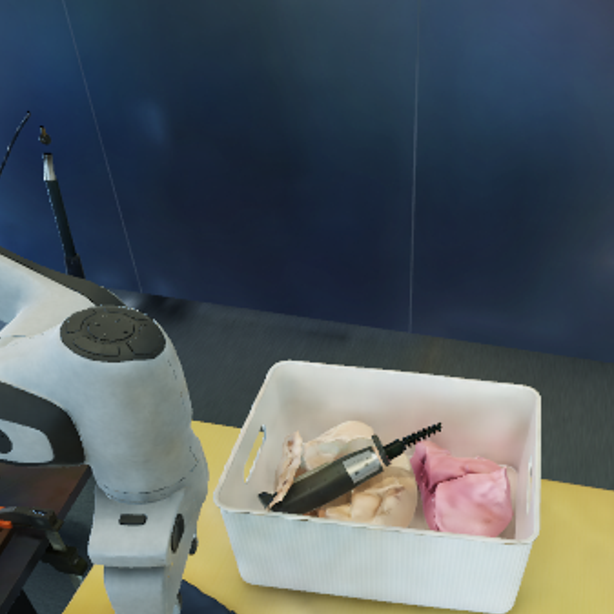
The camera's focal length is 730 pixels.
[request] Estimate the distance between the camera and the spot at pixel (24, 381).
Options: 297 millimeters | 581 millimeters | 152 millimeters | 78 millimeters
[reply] 581 millimeters
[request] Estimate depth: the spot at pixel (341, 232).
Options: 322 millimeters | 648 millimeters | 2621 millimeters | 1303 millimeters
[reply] 2621 millimeters
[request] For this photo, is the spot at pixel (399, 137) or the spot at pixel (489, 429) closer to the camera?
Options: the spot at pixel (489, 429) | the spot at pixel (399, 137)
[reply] the spot at pixel (489, 429)
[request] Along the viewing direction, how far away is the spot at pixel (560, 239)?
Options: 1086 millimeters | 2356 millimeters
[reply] 2356 millimeters
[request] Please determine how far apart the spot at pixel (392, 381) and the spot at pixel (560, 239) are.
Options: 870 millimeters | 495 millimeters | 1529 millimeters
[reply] 1529 millimeters
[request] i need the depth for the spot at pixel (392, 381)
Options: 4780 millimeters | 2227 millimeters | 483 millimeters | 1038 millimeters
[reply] 1038 millimeters
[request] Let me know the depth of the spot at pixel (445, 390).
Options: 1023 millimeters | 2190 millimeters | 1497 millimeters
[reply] 1023 millimeters
